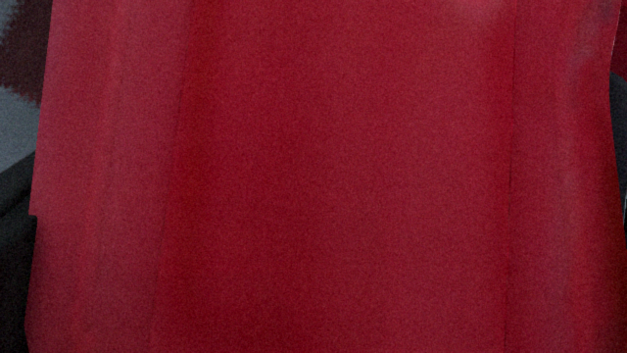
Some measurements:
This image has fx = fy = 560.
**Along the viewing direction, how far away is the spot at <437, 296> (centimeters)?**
5 cm

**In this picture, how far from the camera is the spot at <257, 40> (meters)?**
0.05 m

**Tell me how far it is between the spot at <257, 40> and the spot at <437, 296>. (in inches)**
1 in

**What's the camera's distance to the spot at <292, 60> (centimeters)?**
5 cm

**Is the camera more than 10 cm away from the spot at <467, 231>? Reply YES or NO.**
NO

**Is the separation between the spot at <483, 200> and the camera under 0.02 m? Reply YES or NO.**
NO

